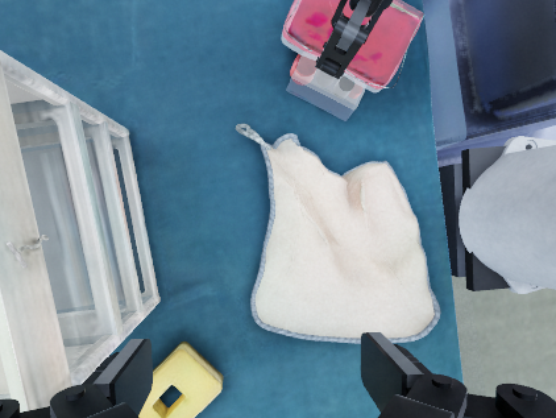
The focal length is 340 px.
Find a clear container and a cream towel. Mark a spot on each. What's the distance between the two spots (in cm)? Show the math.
Clear container: at (327, 94), depth ≈ 37.5 cm
Cream towel: at (328, 273), depth ≈ 39.5 cm
Gap in the image plane ≈ 19.9 cm
Depth gap = 39.5 − 37.5 = 2.0 cm
Total distance = √(gap in the image plane² + depth gap²) = √(19.9² + 2.0²) = 20.0 cm
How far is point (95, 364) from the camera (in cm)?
23.9
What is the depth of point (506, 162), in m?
0.385
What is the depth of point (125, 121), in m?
0.398
